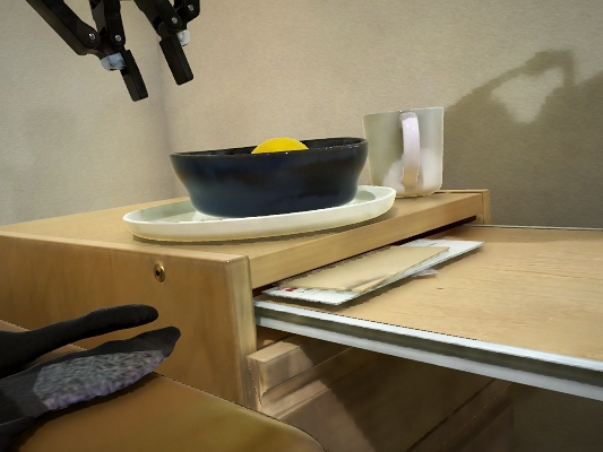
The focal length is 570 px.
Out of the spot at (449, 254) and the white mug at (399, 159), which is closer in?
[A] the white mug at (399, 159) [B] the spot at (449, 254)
B
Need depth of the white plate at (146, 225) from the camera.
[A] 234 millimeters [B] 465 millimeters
B
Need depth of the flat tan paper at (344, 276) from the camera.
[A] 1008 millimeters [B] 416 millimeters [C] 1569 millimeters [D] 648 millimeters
B
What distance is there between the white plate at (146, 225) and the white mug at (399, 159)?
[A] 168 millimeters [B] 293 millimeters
B
